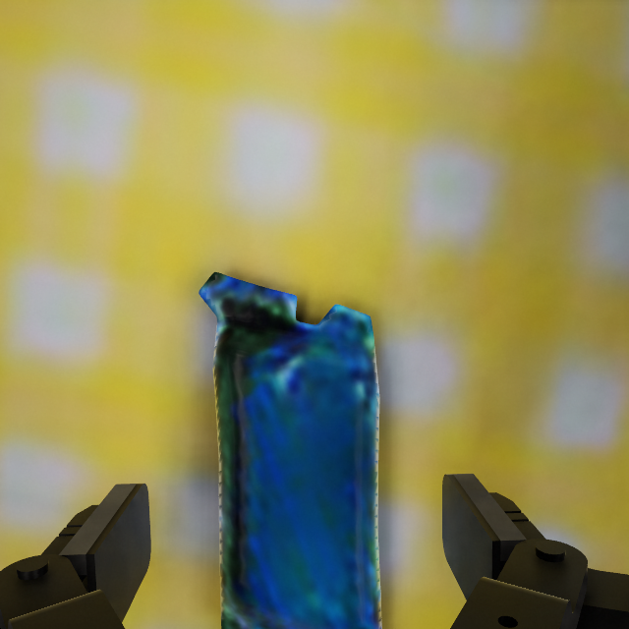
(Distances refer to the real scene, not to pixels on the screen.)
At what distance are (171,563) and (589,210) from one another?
16.3 cm

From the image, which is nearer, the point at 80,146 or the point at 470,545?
the point at 470,545

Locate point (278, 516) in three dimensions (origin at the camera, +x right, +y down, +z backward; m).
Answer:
(-0.010, 0.054, -0.156)

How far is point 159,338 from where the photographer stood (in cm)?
17.1

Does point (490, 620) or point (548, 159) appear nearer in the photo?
point (490, 620)

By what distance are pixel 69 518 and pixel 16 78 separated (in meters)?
0.128

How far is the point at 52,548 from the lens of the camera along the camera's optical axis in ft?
0.386

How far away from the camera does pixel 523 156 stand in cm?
16.9

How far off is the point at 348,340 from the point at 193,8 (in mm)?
102

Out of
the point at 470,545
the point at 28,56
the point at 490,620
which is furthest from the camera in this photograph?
the point at 28,56

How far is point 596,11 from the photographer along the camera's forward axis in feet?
0.542

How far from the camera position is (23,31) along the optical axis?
0.162 meters

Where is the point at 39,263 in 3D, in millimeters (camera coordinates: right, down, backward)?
(-79, -15, -168)

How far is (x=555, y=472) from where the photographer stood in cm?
17.8

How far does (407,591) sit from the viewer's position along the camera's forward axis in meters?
0.180

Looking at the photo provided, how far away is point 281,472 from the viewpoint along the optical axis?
154 millimetres

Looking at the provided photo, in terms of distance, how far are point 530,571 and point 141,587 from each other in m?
0.127
